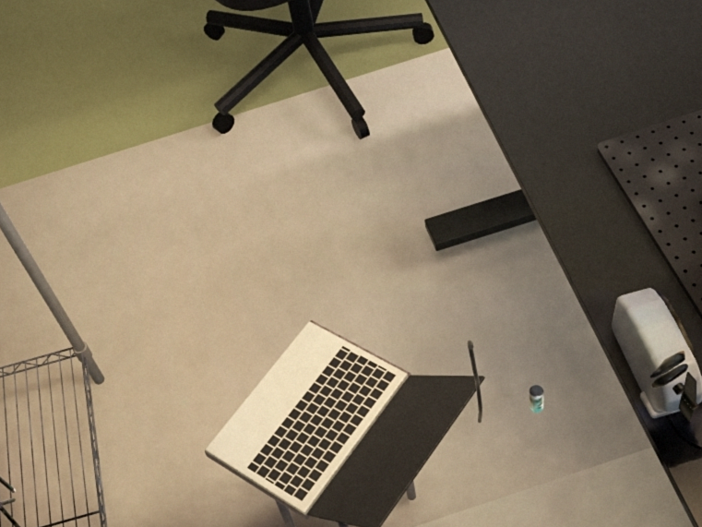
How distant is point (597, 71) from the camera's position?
1.800 m

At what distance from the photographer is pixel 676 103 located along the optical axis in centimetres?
173.8

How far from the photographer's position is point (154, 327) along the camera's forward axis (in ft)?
8.409

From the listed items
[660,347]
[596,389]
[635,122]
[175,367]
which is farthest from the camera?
[175,367]

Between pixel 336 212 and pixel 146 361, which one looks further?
pixel 336 212

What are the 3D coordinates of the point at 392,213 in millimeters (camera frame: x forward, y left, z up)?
(2672, -99, 120)

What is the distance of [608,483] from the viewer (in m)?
2.202

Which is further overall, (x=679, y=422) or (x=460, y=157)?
(x=460, y=157)

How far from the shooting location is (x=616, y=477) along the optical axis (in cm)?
220.6

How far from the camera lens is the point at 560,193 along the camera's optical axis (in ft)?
5.449

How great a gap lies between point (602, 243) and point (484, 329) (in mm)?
869

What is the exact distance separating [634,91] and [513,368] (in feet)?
2.613

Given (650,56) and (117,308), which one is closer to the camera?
(650,56)

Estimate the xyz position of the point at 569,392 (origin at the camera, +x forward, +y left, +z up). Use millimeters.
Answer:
(2330, -456, -269)

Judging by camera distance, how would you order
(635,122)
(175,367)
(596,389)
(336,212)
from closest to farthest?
(635,122)
(596,389)
(175,367)
(336,212)

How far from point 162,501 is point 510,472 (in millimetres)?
718

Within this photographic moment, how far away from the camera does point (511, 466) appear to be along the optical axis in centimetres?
224.8

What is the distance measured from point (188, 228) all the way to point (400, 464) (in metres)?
1.249

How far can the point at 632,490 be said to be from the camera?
2187 millimetres

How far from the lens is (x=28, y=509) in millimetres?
2326

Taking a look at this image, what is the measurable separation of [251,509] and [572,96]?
3.494ft

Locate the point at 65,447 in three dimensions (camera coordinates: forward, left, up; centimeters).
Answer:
(240.4, 62.3, -40.0)

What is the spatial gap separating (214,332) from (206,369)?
9.8 cm
